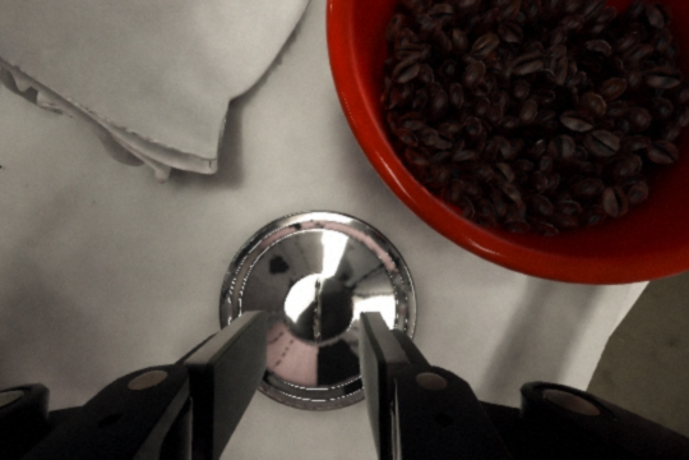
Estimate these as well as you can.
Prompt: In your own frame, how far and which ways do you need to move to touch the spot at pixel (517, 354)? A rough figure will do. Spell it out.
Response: right ten centimetres; down two centimetres; forward three centimetres

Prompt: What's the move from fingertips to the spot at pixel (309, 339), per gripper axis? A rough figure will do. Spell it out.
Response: left one centimetre; down two centimetres; forward three centimetres

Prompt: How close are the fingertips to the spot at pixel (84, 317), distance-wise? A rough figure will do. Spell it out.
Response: thirteen centimetres

